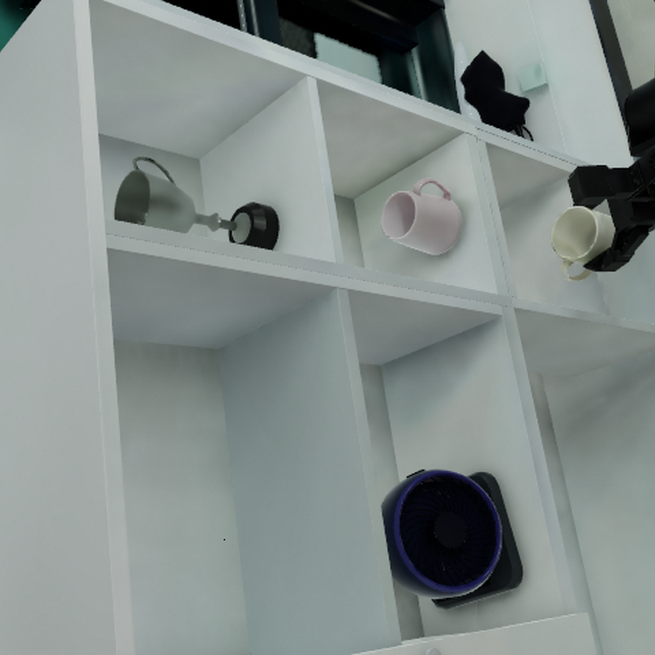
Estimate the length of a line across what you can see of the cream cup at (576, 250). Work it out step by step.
Real span ~ 11.3 cm
Opposite edges: (567, 279), (590, 209)
Apparent span = sqrt((590 - 567)**2 + (279 - 209)**2) = 74 px
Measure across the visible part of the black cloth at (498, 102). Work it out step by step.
Real span ~ 10.4 cm
Opposite edges: (480, 118), (510, 92)
Apparent span = sqrt((510 - 480)**2 + (118 - 92)**2) = 40 px
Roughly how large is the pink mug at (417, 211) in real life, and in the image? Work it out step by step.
Real span ~ 11.4 cm
Opposite edges: (386, 201), (460, 226)
Apparent span = sqrt((460 - 386)**2 + (226 - 201)**2) = 78 px
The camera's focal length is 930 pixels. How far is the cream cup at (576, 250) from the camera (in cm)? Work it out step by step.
Distance = focal length * real span / apparent span = 930 * 11.3 / 74 = 142.0 cm
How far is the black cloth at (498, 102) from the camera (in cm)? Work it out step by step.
Distance = focal length * real span / apparent span = 930 * 10.4 / 40 = 241.8 cm
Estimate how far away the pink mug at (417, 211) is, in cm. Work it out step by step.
Distance = focal length * real span / apparent span = 930 * 11.4 / 78 = 135.9 cm
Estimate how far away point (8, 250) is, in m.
1.02
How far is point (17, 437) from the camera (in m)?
0.95
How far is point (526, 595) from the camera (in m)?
1.22
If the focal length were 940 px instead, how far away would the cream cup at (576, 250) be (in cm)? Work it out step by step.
Distance = focal length * real span / apparent span = 940 * 11.3 / 74 = 143.5 cm
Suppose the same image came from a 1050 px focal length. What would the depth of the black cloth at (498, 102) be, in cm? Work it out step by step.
Distance = focal length * real span / apparent span = 1050 * 10.4 / 40 = 273.0 cm
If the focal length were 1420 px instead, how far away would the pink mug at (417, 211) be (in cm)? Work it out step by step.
Distance = focal length * real span / apparent span = 1420 * 11.4 / 78 = 207.5 cm
